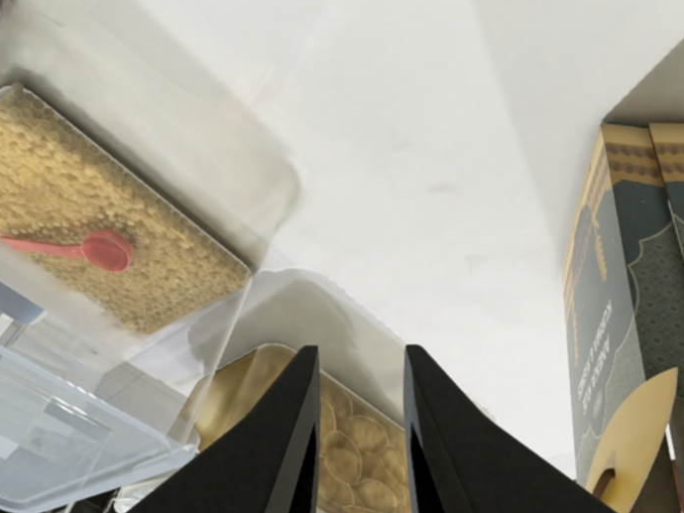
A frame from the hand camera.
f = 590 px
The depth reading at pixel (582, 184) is 32.2 cm.
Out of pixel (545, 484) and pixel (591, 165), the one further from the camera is pixel (591, 165).
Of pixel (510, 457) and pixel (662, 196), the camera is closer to pixel (510, 457).
